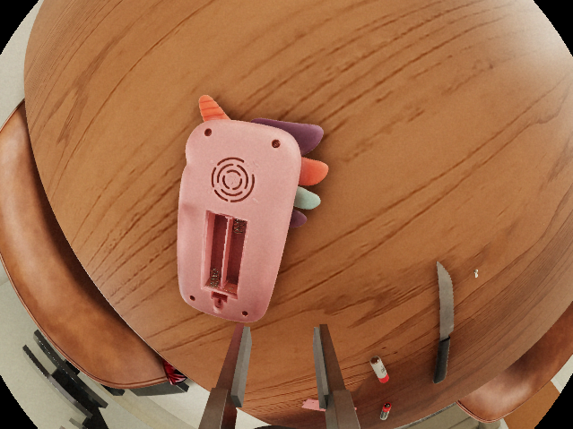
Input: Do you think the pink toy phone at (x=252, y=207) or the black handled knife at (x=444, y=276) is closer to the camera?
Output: The pink toy phone.
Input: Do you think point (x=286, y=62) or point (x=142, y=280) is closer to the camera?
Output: Point (x=286, y=62).
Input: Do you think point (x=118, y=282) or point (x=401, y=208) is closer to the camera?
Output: Point (x=401, y=208).
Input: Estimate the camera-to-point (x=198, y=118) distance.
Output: ~5.1 inches.
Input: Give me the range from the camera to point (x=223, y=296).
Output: ~5.5 inches.
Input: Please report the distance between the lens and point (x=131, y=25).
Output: ~4.2 inches.
